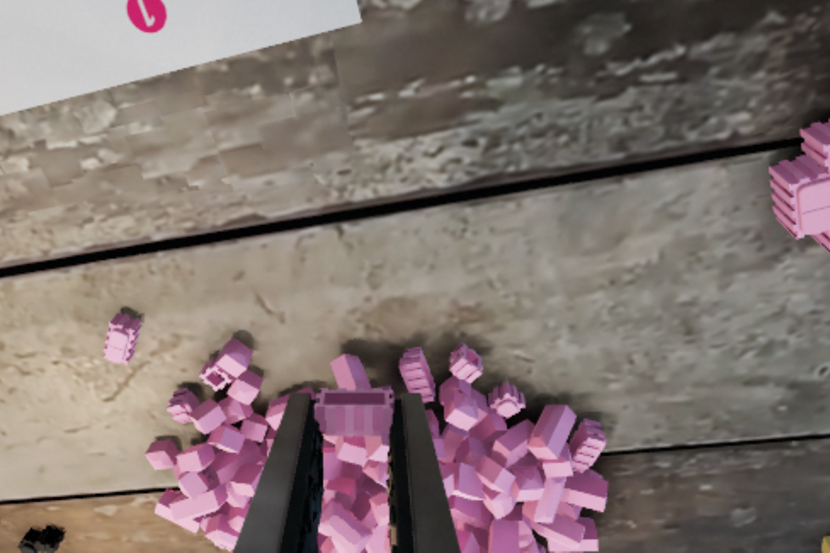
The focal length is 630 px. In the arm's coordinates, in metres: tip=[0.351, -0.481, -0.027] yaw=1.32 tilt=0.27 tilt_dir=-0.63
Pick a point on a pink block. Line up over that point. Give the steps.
Pink block: at (417, 371)
Going straight down, the gripper lands at: (381, 294)
Offset right in the picture ≈ 0.012 m
Offset up in the picture ≈ -0.021 m
Picture right, in the arm's axes = (cos(yaw), sin(yaw)) = (cos(1.32), sin(1.32)) = (0.248, 0.969)
Picture up, in the arm's axes = (-sin(yaw), cos(yaw)) = (-0.969, 0.248)
Move = offset right × picture right + offset up × picture up = 0.012 × (0.248, 0.969) + (-0.021) × (-0.969, 0.248) = (0.023, 0.006) m
Goal = tip + move = (0.351, -0.481) + (0.023, 0.006) = (0.374, -0.475) m
Distance to move = √(0.023² + 0.006²) = 0.024 m
Lined up before moving (within 0.02 m)? 0.024 ≥ 0.02, so no
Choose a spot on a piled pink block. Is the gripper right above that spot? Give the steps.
Piled pink block: at (225, 436)
Going straight down, the gripper lands at: (381, 294)
Offset right in the picture ≈ -0.045 m
Offset up in the picture ≈ -0.046 m
Picture right, in the arm's axes = (cos(yaw), sin(yaw)) = (cos(1.32), sin(1.32)) = (0.248, 0.969)
Picture up, in the arm's axes = (-sin(yaw), cos(yaw)) = (-0.969, 0.248)
Move = offset right × picture right + offset up × picture up = -0.045 × (0.248, 0.969) + (-0.046) × (-0.969, 0.248) = (0.033, -0.055) m
Goal = tip + move = (0.351, -0.481) + (0.033, -0.055) = (0.384, -0.536) m
Distance to move = √(0.033² + (-0.055)²) = 0.064 m
Lined up (within 0.02 m)? 0.064 ≥ 0.02, so no
